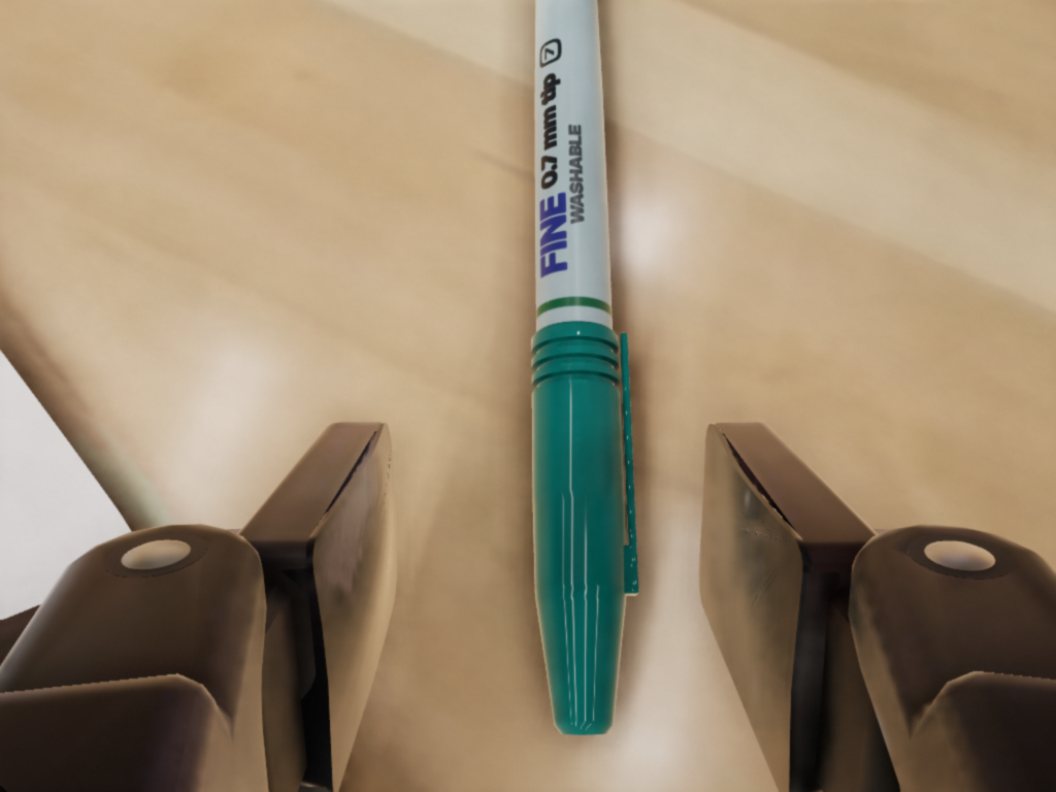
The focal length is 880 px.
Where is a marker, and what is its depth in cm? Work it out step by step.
Position in the image: (565, 103)
Edges: (535, 166), (606, 164)
Span in pixels = sqrt((606 - 535)^2 + (166 - 164)^2) = 71 px
Real span: about 1.0 cm
Depth = focal length * real span / span in pixels = 880 * 1.0 / 71 = 12.4 cm
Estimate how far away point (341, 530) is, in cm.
7.3
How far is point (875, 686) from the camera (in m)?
0.047
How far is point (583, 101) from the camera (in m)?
0.129
